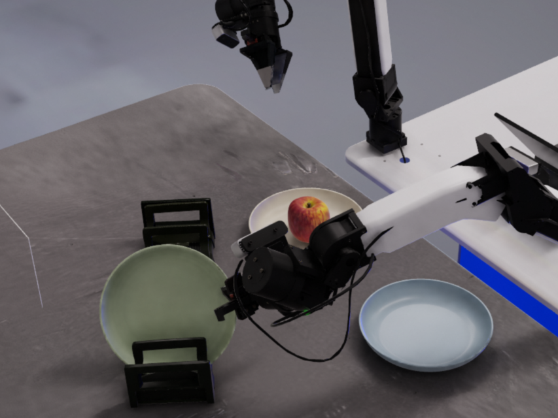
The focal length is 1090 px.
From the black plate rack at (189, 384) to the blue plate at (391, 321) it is 1 ft.
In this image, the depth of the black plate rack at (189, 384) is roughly 5 ft.
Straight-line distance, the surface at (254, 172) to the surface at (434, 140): 1 ft.
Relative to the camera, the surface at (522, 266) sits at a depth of 6 ft.
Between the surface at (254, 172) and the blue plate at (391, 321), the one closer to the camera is the blue plate at (391, 321).
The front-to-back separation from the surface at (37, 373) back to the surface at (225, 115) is 2 ft.
